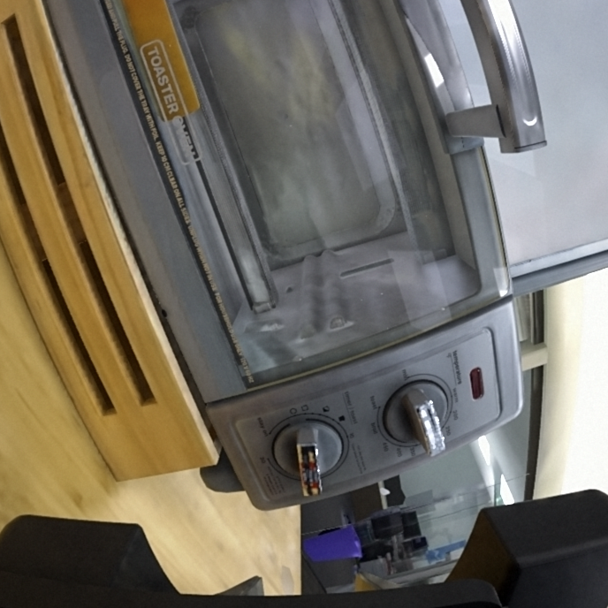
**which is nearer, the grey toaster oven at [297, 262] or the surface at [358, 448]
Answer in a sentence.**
Of the grey toaster oven at [297, 262] and the surface at [358, 448], the lower depth value goes to the grey toaster oven at [297, 262].

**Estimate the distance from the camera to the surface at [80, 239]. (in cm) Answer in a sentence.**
The camera sees the surface at [80, 239] at a depth of 20.1 cm.

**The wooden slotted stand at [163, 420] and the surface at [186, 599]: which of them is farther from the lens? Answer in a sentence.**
Out of the wooden slotted stand at [163, 420] and the surface at [186, 599], the one further from the camera is the wooden slotted stand at [163, 420].

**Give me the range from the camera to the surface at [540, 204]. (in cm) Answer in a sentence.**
The distance from the camera to the surface at [540, 204] is 57.5 cm.

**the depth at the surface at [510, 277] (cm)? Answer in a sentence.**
The surface at [510, 277] sits 23.7 cm from the camera.

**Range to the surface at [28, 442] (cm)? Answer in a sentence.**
From the viewpoint of this photo, the surface at [28, 442] is 17.8 cm away.

